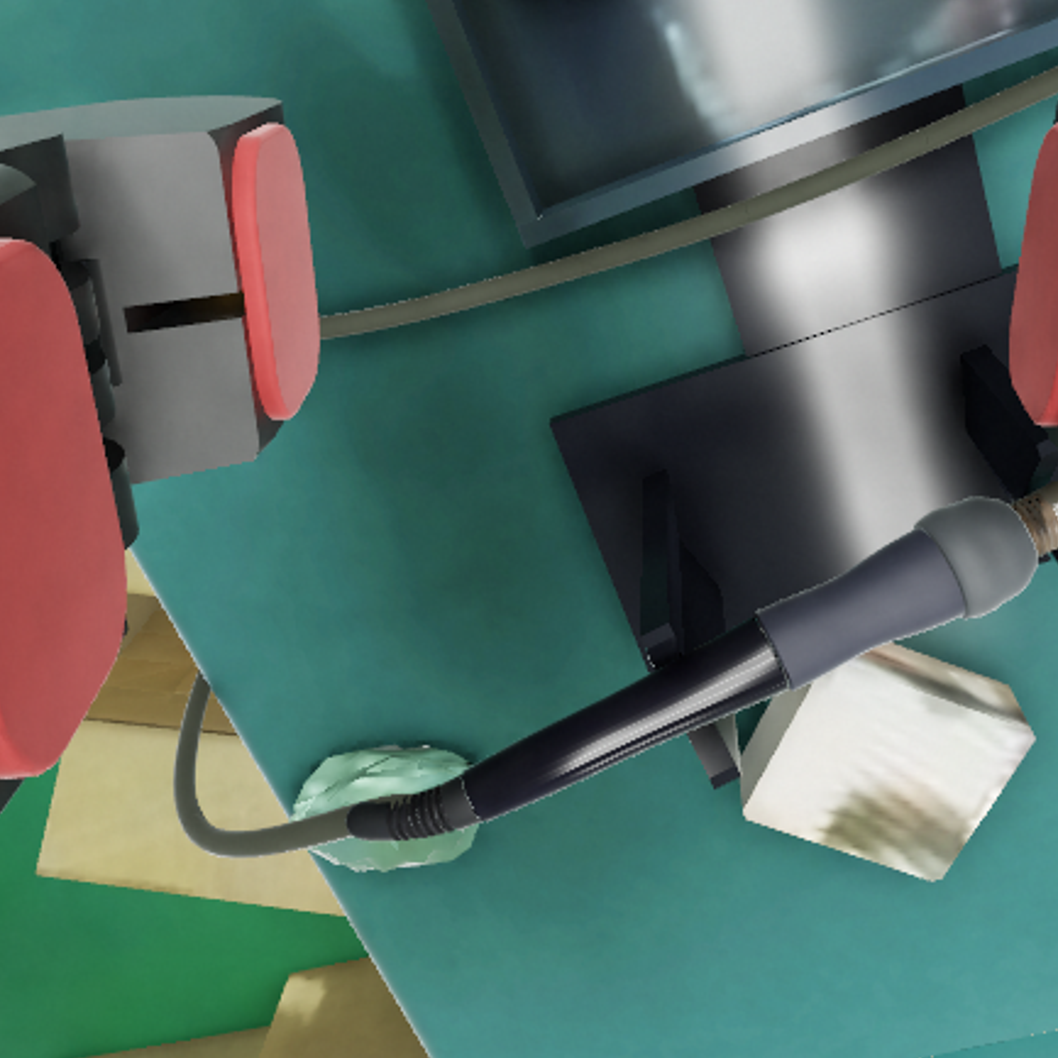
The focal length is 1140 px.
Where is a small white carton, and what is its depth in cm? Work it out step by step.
Pixel: (897, 788)
Endpoints: (765, 711), (996, 794)
Apparent size = √((996 - 765)² + (794 - 711)²) = 245 px
Real size ≈ 6.3 cm
Depth = focal length · real size / apparent size = 1140 · 6.3 / 245 = 29.3 cm
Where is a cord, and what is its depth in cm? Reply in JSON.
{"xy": [1034, 94], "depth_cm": 23.8}
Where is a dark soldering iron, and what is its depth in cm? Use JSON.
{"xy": [949, 568], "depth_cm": 21.4}
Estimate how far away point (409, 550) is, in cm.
30.0
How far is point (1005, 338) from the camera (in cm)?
26.3
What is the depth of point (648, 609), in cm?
22.0
